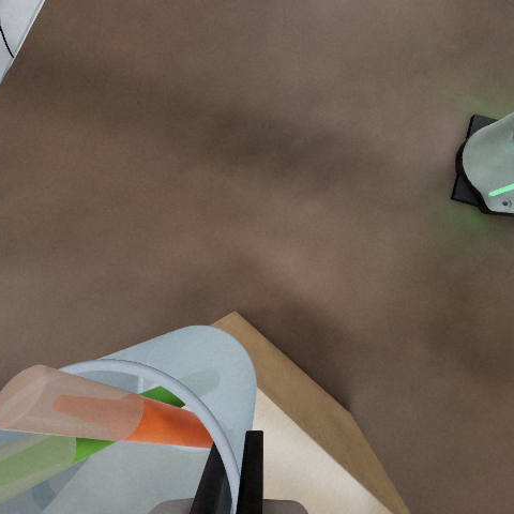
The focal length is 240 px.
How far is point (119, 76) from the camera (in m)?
0.496
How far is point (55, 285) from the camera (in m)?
0.444
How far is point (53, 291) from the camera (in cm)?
44.3
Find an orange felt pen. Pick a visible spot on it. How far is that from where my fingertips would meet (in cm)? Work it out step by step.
Where the fingertips would meet: at (241, 456), depth ≈ 9.2 cm
Orange felt pen: at (73, 403), depth ≈ 6.6 cm
Forward = object depth - fingertip depth = 6.6 - 9.2 = -2.6 cm
Right of the fingertips ≈ -4.4 cm
Down from the fingertips ≈ -3.7 cm
Distance = sqrt(forward^2 + right^2 + down^2) = sqrt((-2.6)^2 + (-4.4)^2 + (-3.7)^2) = 6.3 cm
